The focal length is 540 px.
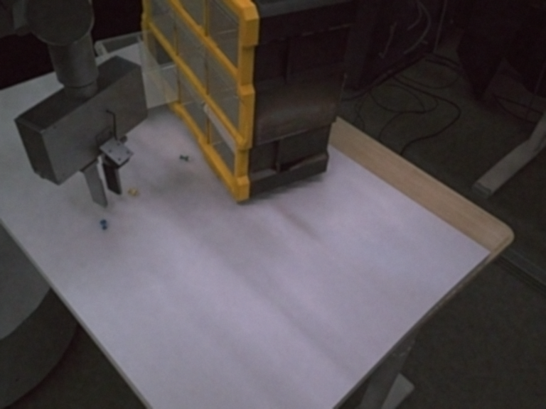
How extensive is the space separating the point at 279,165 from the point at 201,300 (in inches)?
9.01

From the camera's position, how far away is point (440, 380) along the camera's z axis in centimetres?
134.8

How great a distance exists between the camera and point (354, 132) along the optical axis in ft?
3.278

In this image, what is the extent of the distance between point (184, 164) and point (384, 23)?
160.7cm

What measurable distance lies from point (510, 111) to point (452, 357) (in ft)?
4.061

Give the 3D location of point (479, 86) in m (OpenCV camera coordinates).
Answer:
(0.819, -0.466, 2.138)

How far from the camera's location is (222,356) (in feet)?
2.098

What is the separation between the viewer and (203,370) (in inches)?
24.63

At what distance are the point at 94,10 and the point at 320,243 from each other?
1.545 metres

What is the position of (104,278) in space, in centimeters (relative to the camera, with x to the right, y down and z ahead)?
(-22.0, 9.7, 70.5)

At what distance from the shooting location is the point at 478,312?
150.1 centimetres

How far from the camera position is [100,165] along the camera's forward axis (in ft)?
2.810

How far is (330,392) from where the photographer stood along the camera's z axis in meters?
0.618

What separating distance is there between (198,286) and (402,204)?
0.345 m

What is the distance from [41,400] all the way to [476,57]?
196.2cm

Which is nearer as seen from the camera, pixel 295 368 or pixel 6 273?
pixel 295 368

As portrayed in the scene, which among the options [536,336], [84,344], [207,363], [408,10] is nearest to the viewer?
[207,363]

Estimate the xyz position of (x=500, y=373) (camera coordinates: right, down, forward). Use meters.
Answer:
(0.578, 0.431, 1.372)

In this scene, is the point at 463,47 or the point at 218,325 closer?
the point at 218,325

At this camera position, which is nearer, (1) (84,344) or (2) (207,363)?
(2) (207,363)

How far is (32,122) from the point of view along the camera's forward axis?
0.601 metres

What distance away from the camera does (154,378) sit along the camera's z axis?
61.4 cm

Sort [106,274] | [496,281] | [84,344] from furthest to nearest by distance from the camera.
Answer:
[496,281]
[84,344]
[106,274]
